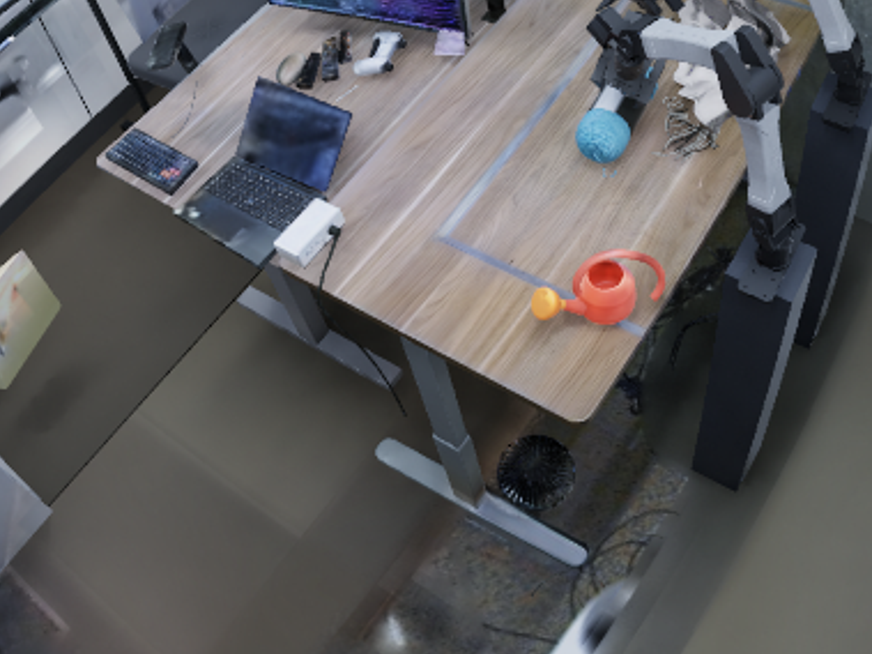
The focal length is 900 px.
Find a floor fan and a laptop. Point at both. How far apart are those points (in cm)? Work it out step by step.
Floor fan: at (532, 461), depth ~ 225.9 cm
Laptop: at (238, 208), depth ~ 206.8 cm
Gap across the image ~ 98.0 cm
Depth gap = 225.9 - 206.8 = 19.1 cm
Distance = sqrt(gap across the image**2 + depth gap**2) = sqrt(98.0**2 + 19.1**2) = 99.8 cm
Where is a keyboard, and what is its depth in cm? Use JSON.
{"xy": [153, 160], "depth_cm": 225.4}
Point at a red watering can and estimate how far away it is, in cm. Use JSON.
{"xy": [597, 295], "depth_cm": 151.1}
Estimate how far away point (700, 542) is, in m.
2.077
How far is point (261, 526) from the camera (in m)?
2.454
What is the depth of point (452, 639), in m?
2.112
